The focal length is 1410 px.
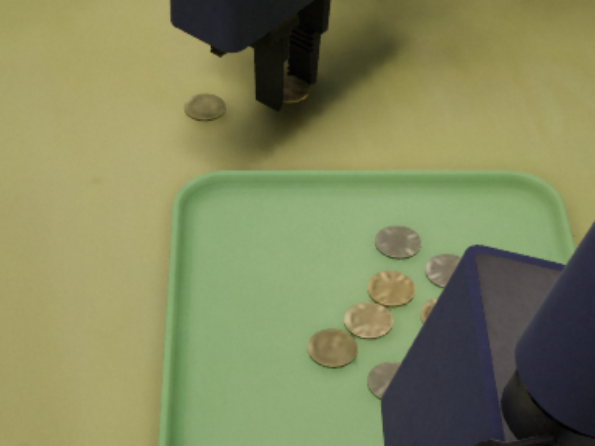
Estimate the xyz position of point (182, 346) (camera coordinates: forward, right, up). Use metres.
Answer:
(0.670, -0.055, -0.059)

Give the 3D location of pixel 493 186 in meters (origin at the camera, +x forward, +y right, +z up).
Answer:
(0.758, 0.106, 0.020)

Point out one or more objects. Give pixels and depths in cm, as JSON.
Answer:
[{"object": "token", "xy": [378, 287], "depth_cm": 69.9}, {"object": "silver coin", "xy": [406, 239], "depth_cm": 72.5}]

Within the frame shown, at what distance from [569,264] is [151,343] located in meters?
0.311

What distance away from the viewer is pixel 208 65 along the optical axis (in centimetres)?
83.7

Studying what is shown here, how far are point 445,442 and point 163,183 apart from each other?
0.331 m

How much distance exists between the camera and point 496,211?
0.746 m

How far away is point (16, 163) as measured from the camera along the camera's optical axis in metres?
0.768

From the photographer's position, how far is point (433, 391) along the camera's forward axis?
0.487 meters

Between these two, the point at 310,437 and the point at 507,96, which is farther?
the point at 507,96

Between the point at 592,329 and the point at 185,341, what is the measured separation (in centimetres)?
31.2

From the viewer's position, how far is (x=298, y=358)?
667 millimetres

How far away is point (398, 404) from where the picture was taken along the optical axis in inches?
20.40

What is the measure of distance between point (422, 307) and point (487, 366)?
239 mm

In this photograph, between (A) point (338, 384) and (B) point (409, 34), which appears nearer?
(A) point (338, 384)

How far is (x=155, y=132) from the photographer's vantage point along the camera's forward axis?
0.791m

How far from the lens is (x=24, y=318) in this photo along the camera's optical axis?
0.685 metres

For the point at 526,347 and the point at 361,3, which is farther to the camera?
the point at 361,3
